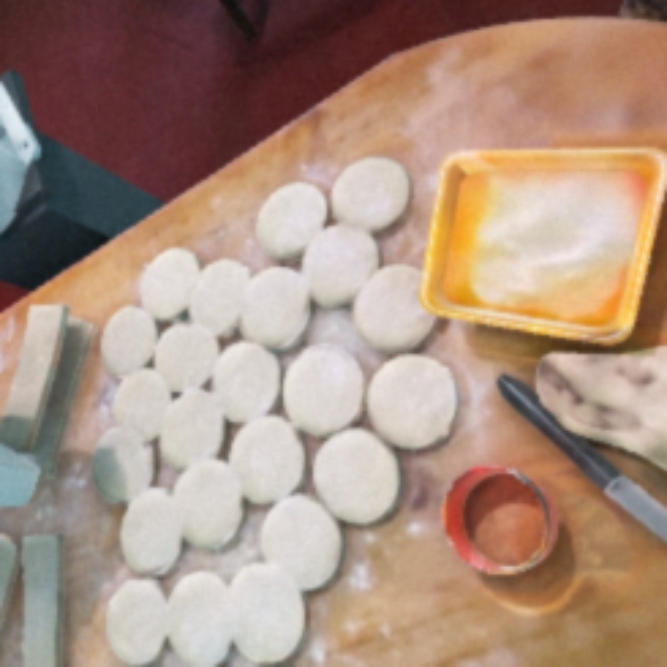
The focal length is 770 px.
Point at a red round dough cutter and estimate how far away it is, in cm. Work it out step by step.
Position in the image: (461, 485)
Opposite edges: (441, 519), (558, 519)
Size in pixels = 558 - 441 = 117 px
True size ~ 7.4 cm
Distance = focal length * true size / size in pixels = 770 * 7.4 / 117 = 48.7 cm
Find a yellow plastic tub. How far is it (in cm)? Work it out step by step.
Position in the image: (594, 219)
Opposite edges: (433, 213), (650, 249)
Size in pixels = sqrt((650 - 433)**2 + (249 - 213)**2) = 220 px
True size ~ 15.1 cm
Distance = focal length * true size / size in pixels = 770 * 15.1 / 220 = 52.9 cm
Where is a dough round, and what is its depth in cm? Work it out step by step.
Position in the image: (366, 200)
Opposite edges: (359, 228), (386, 158)
Size in pixels = sqrt((386 - 359)**2 + (228 - 158)**2) = 75 px
True size ~ 6.5 cm
Distance = focal length * true size / size in pixels = 770 * 6.5 / 75 = 66.7 cm
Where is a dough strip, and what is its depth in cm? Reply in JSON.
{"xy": [44, 360], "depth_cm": 76.9}
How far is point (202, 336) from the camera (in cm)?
71.9
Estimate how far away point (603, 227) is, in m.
0.540
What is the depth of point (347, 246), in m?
0.661
